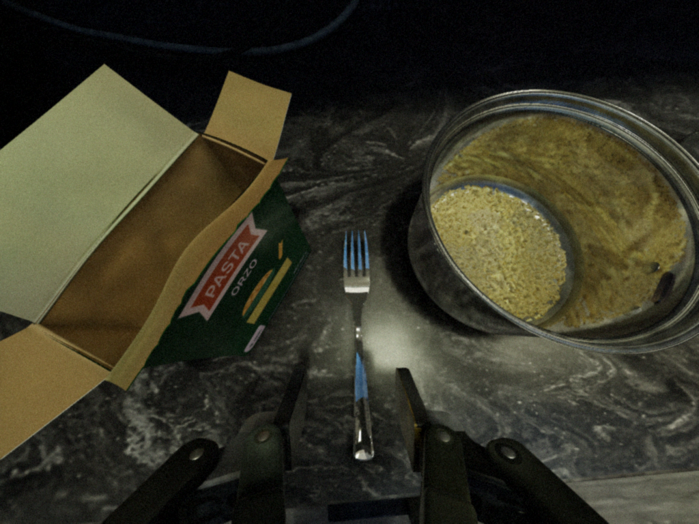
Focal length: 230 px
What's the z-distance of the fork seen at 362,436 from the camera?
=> Approximately 184 millimetres.
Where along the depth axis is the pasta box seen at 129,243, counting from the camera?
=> Approximately 116 millimetres.
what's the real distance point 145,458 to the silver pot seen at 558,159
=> Approximately 420 millimetres.
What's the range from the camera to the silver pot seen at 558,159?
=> Approximately 199 millimetres.
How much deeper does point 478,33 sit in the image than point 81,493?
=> Approximately 158 millimetres.
